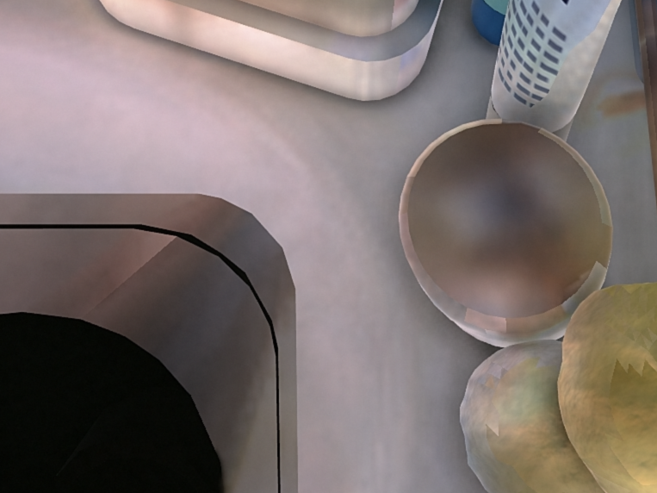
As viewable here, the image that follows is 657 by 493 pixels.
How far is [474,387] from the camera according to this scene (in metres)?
0.247

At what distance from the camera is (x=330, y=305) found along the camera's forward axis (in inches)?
12.49

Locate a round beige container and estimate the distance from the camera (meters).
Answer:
(498, 256), 0.251 meters

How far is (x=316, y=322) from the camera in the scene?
32.4 centimetres

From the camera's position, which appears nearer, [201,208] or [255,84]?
[201,208]

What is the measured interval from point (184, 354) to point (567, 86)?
0.254 m

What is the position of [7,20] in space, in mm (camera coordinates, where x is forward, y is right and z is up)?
(335, -117, 83)

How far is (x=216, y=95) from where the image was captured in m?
0.325

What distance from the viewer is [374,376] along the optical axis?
294 millimetres

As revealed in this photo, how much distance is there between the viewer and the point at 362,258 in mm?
304

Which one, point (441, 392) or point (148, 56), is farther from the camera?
point (148, 56)

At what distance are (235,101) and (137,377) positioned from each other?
0.292m

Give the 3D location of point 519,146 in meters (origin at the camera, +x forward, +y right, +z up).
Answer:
(0.260, 0.055, 0.029)

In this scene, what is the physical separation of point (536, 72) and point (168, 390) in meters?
0.238

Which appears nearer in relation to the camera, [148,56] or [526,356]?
[526,356]

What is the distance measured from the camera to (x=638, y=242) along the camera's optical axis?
0.283 meters

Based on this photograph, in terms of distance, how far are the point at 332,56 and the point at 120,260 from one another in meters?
0.278

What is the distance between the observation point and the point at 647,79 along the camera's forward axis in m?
0.291
